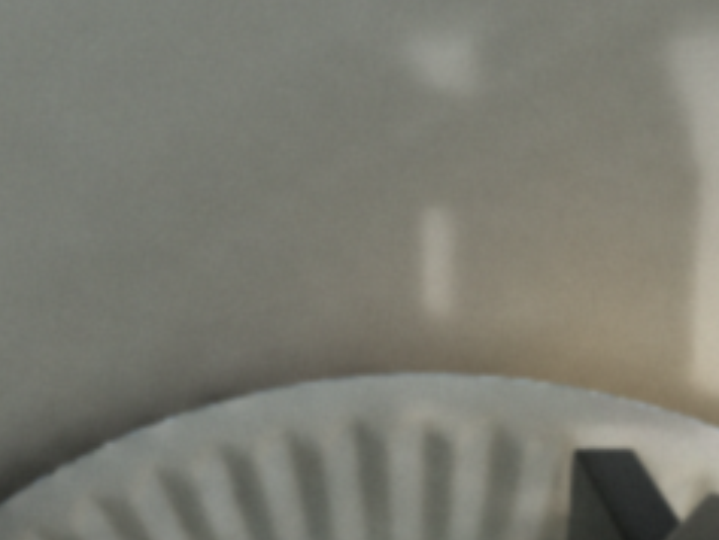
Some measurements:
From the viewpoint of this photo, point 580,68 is seven inches away.
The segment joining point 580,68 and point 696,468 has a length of two inches.
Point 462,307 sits eight inches from the camera.
